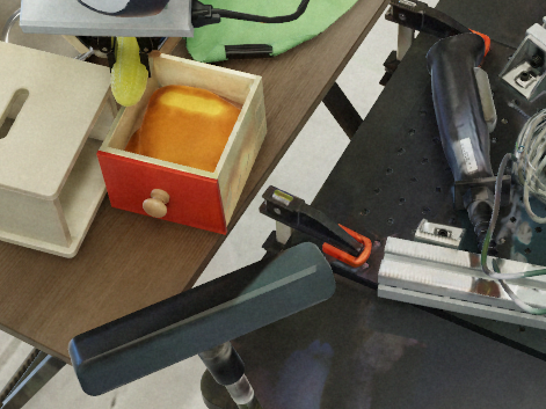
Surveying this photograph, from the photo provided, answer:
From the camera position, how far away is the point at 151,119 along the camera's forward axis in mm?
1312

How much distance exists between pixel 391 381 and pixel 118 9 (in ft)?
1.334

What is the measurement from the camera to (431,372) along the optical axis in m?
1.169

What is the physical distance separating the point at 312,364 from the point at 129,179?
0.252 meters

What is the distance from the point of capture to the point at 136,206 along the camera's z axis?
1317 mm

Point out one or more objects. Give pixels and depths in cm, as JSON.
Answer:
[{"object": "wooden drawer", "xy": [148, 179], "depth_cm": 126.8}, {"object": "wooden box", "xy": [15, 156], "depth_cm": 123.6}, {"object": "black cylinder", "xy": [449, 70], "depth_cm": 128.2}]

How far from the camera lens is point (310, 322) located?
3.944ft

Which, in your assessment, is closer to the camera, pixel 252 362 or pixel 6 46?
pixel 252 362

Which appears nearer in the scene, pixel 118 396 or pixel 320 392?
pixel 320 392

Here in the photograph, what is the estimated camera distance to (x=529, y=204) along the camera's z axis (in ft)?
3.972

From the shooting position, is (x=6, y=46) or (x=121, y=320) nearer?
(x=121, y=320)

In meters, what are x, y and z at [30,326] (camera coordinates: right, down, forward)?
(-0.219, 0.110, 1.267)

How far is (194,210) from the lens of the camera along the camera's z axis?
1.288 m

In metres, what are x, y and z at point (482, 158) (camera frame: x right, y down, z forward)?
(0.189, -0.042, 1.221)

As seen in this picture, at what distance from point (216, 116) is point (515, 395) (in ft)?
1.271

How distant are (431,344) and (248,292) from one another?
351 mm

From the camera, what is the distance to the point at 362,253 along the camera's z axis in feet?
3.979

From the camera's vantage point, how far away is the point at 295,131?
1376mm
